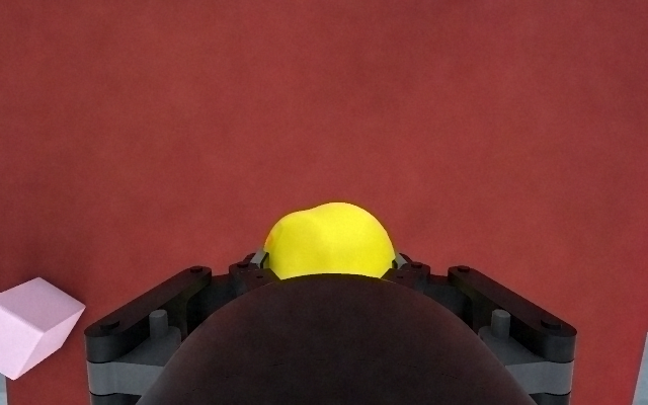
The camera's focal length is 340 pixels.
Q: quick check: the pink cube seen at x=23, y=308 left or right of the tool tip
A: Left.
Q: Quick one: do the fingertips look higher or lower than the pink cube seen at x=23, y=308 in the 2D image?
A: Higher.
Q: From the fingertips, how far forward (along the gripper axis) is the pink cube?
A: 7.5 centimeters.
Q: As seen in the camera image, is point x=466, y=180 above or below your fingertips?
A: Above.
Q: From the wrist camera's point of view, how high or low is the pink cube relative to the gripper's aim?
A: Down by 6.1 centimeters.
